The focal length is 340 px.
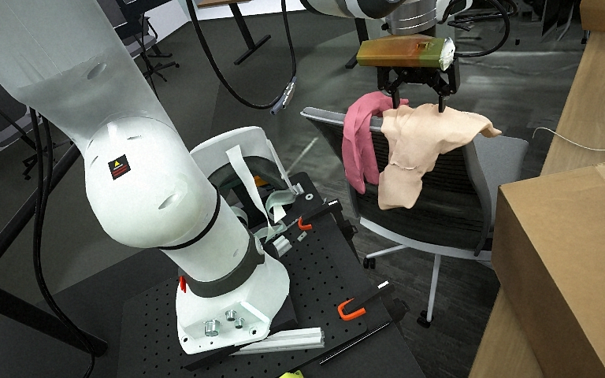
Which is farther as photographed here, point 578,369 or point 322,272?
point 322,272

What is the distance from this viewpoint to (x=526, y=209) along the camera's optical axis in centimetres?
57.8

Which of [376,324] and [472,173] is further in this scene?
[472,173]

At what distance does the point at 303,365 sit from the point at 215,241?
273 mm

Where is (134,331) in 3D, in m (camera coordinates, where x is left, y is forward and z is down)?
(0.349, 0.706, 0.295)

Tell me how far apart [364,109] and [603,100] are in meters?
0.829

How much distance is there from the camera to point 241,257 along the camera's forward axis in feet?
1.652

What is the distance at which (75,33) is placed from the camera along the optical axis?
27.8 centimetres

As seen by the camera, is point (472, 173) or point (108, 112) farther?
point (472, 173)

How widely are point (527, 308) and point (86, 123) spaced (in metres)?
0.757

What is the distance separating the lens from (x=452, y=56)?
479mm

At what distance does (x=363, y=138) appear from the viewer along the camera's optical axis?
2.498 feet

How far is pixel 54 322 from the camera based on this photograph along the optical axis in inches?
24.56

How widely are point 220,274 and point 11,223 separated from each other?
41.3 cm

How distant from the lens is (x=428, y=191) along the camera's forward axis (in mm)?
1022

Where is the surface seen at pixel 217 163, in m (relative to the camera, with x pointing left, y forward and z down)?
(0.169, 0.671, -0.051)

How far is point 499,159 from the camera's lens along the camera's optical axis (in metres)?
1.168

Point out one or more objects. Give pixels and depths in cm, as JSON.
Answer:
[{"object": "long thin black strip", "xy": [365, 335], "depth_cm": 55.6}]
